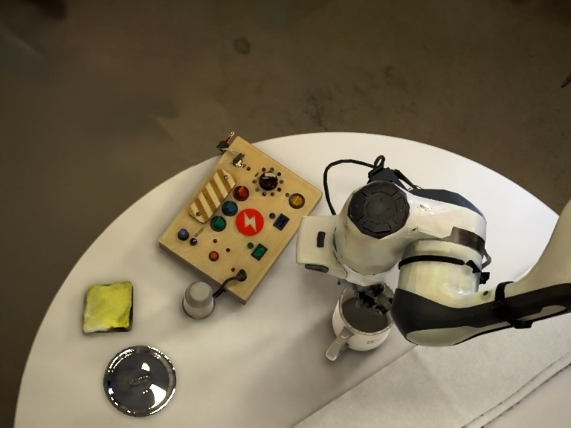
distance from camera to the spot at 534,74? (Unit: feet) Leave out the unit. Answer: 10.4
Is the spot at 186,134 nearer than 4 feet to the camera or not? Return a boolean. Answer: false
What's the depth of the yellow sponge near 114,316 in this frame? (Unit: feet) Leave out the unit. Answer: 7.2
